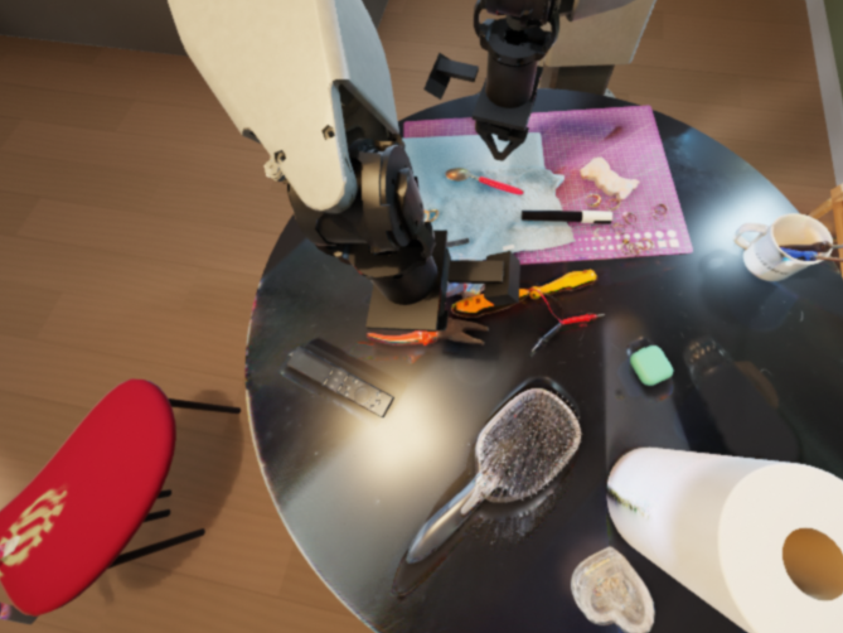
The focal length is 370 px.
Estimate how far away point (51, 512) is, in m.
0.788
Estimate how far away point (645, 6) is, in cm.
61.6
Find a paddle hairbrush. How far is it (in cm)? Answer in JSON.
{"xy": [543, 436], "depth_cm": 47.4}
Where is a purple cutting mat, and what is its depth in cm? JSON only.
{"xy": [620, 130], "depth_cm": 66.3}
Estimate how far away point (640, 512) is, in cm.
37.5
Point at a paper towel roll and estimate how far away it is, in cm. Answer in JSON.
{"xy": [817, 573], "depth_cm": 26.8}
